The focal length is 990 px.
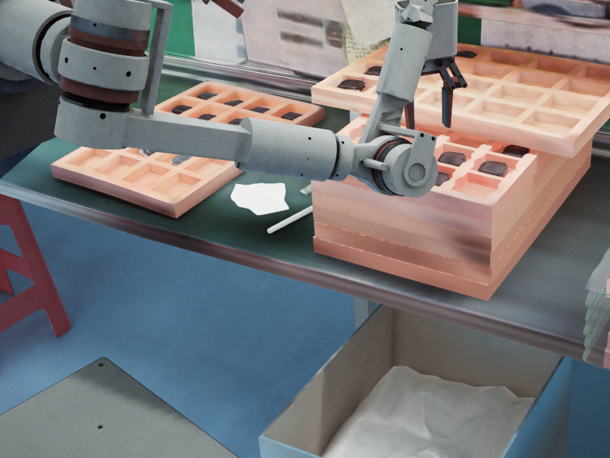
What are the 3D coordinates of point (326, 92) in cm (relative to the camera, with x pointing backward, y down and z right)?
(-175.4, -24.2, 3.8)

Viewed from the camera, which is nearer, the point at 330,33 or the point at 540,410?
the point at 540,410

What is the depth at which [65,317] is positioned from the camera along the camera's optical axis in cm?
288.9

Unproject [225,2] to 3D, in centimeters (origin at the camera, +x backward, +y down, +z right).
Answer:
(-184.5, -42.2, -14.9)

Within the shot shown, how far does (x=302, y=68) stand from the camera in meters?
2.229

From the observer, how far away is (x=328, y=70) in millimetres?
2189

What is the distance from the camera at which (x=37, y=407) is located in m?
2.015

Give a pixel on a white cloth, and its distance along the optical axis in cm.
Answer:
[264,196], 188.2 cm

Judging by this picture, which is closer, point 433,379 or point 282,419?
point 282,419

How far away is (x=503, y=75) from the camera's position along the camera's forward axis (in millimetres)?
1803

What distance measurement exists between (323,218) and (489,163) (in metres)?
0.293

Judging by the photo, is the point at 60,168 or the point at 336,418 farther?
the point at 60,168

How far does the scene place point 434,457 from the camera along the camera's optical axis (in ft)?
5.400

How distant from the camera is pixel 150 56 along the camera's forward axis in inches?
45.25

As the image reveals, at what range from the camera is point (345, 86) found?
1.780 meters

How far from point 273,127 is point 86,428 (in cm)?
98.5

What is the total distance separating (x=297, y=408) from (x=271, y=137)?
63.0 centimetres

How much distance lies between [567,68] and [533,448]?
69.0cm
